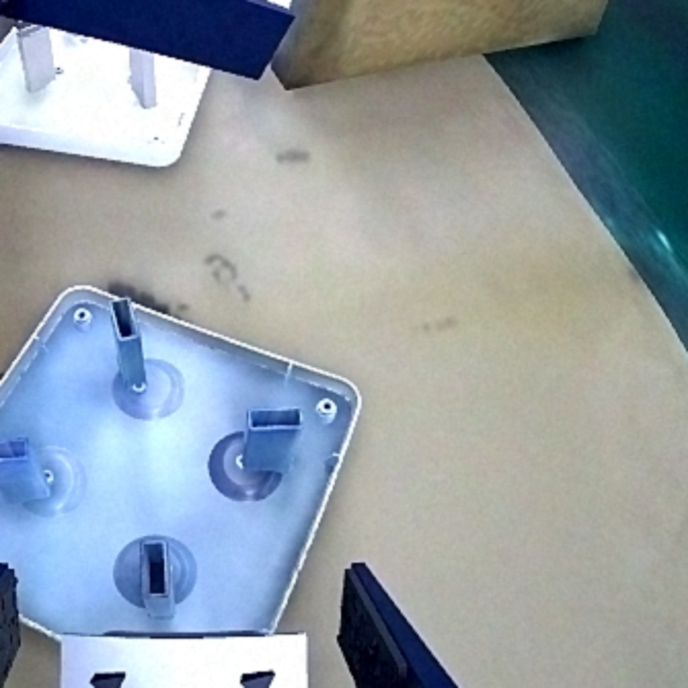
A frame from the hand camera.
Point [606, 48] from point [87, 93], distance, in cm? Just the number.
42.1
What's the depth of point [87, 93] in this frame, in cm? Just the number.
38.3
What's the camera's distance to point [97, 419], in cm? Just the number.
27.5
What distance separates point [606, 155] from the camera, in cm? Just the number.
43.2
